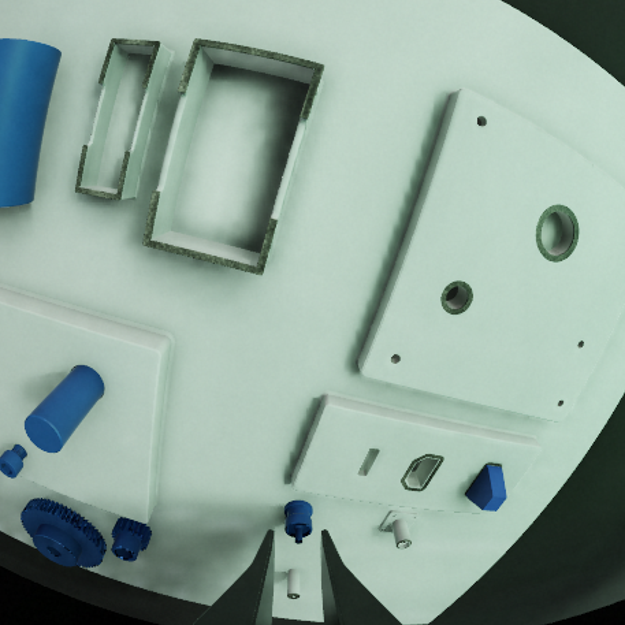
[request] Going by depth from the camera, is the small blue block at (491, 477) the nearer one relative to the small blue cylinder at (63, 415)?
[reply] no
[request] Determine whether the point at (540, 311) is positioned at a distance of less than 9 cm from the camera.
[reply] no
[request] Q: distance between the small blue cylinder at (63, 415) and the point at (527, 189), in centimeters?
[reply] 17.7 cm
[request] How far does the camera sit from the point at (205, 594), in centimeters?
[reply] 21.0 cm
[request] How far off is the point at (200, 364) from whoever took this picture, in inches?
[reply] 5.7 in
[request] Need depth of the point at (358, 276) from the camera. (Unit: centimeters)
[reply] 13.6 cm
